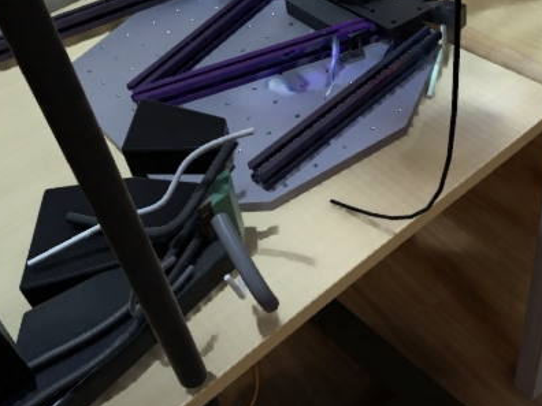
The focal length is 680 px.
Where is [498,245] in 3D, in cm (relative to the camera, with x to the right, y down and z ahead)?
(56.3, 10.4, 164.8)

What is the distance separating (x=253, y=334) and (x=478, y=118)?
0.35 m

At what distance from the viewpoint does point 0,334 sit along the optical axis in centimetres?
50.3

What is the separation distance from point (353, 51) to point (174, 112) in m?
0.23

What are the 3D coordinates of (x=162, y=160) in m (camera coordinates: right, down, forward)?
(-0.111, -0.043, 0.711)

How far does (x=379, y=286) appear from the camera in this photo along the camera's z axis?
1623 millimetres

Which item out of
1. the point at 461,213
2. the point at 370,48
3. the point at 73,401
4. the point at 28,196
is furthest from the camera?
the point at 461,213

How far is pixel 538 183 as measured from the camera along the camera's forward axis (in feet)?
5.82

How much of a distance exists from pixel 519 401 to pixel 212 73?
964 mm

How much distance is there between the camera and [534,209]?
171.1 cm

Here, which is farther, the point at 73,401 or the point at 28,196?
the point at 28,196

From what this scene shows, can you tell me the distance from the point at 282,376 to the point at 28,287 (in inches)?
37.89

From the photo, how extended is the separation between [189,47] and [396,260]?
972mm

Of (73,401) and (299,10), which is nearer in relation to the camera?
(73,401)

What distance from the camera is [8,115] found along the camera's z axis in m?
0.88

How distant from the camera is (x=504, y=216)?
1.71m

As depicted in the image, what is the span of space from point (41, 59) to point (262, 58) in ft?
1.62

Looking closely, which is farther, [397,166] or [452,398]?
[452,398]

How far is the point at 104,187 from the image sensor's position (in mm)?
395

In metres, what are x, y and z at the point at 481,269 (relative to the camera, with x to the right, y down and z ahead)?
(0.506, 0.161, 1.603)

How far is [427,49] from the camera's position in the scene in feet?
2.61

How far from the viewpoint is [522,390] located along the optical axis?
135.2cm

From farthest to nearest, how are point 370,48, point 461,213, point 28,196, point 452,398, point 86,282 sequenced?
point 461,213
point 452,398
point 370,48
point 28,196
point 86,282
